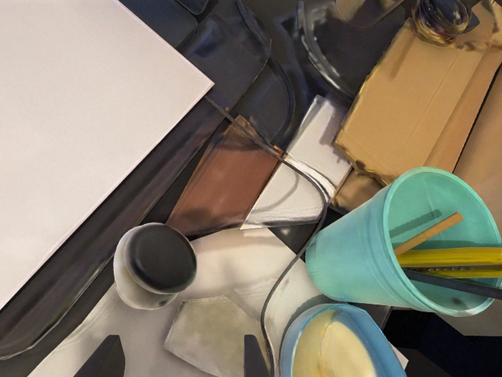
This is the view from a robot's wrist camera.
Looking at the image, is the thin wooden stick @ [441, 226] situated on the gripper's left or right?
Right

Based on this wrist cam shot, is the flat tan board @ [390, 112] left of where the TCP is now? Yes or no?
No

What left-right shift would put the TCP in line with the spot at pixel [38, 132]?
10.0 centimetres to the left

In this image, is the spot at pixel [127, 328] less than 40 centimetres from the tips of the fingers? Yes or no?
Yes

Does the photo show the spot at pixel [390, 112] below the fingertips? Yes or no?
No

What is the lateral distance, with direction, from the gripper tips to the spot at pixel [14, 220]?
10.5 centimetres to the left

